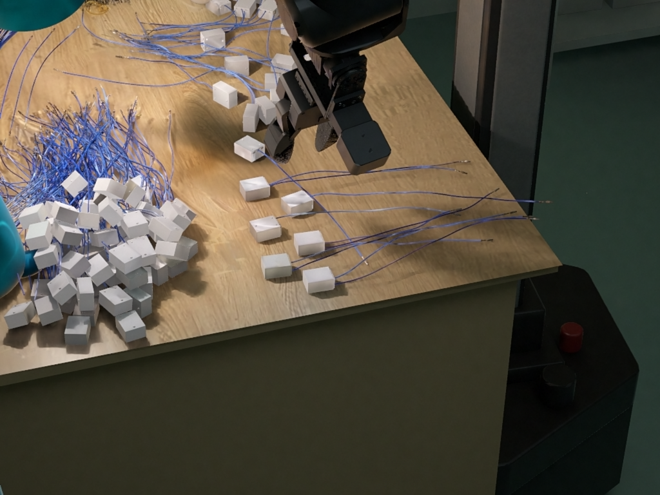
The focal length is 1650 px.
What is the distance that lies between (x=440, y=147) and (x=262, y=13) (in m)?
0.419

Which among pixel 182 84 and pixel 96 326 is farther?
pixel 182 84

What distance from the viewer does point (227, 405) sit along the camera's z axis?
201.4 centimetres

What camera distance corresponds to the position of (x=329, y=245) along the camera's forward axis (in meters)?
2.032

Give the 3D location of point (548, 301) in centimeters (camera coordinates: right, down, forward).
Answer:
(35.7, 8.8, 269.7)

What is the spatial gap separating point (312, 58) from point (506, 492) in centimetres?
89.2

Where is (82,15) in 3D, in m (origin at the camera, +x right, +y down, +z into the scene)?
(-0.369, -0.347, 2.467)

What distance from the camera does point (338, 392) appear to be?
2063mm

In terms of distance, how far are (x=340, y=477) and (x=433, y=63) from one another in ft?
6.078

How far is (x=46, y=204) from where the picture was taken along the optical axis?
6.622ft

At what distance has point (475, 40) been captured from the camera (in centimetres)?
225.4

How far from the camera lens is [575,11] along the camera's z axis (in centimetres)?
381.4

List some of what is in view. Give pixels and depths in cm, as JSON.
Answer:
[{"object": "white block", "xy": [251, 109], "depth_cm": 222.8}]

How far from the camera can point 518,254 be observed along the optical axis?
2024 mm

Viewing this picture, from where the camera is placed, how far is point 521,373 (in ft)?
8.287

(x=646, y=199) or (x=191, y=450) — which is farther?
(x=646, y=199)

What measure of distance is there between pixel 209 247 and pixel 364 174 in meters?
0.251
